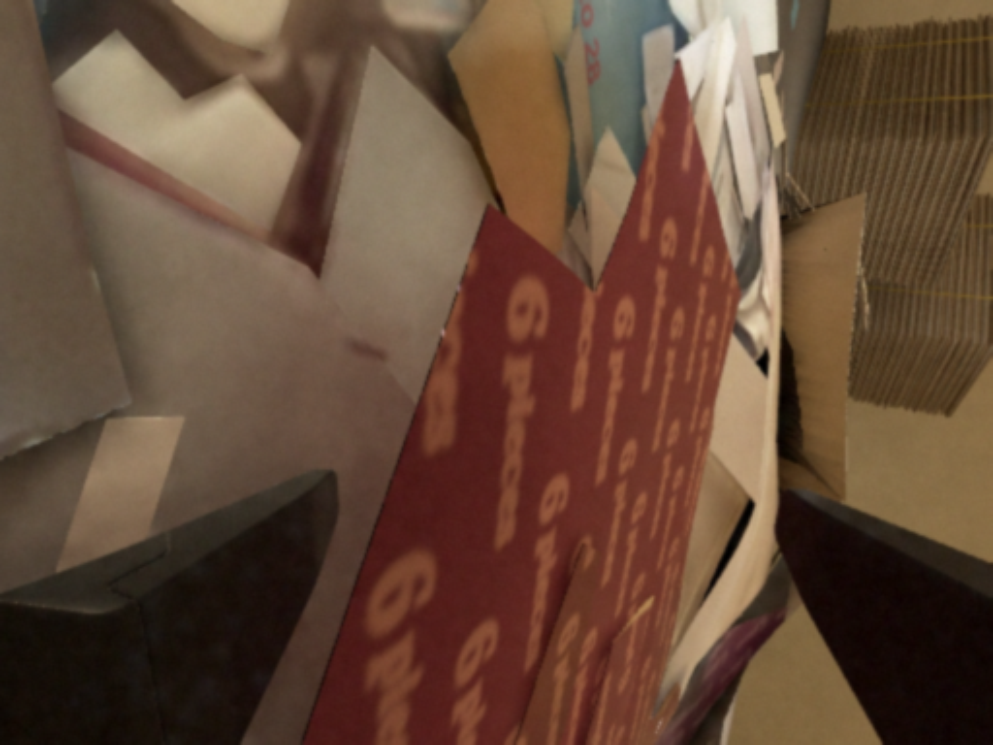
Tell me the sideways distance I'd have to cover to line up with the spot at pixel (689, 598).
Answer: right by 141 millimetres
Could you estimate how far the spot at pixel (547, 387) is from the camera?
Answer: around 129 millimetres
Shift the hand to face the spot at pixel (547, 387): how much over and up or down?
Answer: left by 1 millimetre, then up by 16 millimetres
Do you know how far the fingertips are from the spot at pixel (516, 350)?
Answer: around 31 millimetres
